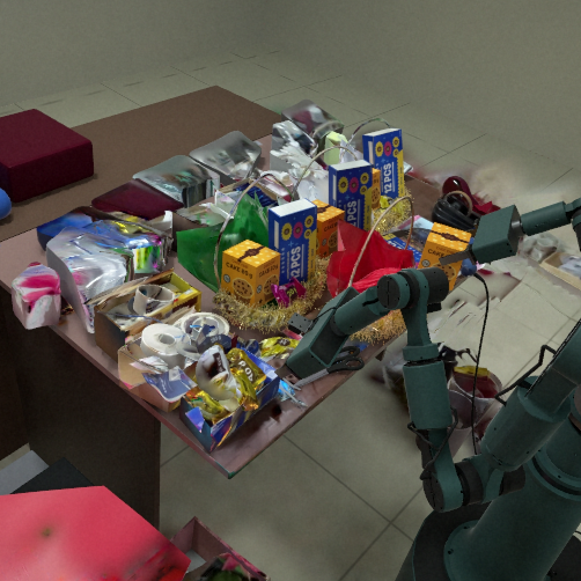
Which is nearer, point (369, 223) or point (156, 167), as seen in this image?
point (369, 223)

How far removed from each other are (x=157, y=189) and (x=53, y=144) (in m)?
0.294

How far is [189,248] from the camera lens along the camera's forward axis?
1.301 m

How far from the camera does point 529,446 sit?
77.8 cm

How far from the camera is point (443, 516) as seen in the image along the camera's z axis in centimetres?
158.3

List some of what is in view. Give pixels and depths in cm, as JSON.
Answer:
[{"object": "blue chocolate box", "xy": [391, 164], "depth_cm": 168.9}, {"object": "white roll", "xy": [159, 333], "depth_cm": 114.3}, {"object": "grey container", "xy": [175, 178], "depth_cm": 168.2}]

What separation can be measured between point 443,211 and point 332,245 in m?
0.450

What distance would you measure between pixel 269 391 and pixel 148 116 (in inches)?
50.06

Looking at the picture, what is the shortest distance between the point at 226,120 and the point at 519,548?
1.549 m

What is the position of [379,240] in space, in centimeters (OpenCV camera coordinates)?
(21.1, -12.0, 150.6)

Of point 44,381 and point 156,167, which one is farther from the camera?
point 156,167

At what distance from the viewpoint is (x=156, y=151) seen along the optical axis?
190.9 centimetres

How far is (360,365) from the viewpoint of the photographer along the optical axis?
1285mm

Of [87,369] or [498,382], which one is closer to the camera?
[87,369]

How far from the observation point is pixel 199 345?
1113 millimetres

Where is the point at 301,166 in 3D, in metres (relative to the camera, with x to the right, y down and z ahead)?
(0.029, -0.331, 1.682)

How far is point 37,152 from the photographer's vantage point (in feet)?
5.203

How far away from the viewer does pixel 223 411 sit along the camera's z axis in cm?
108.4
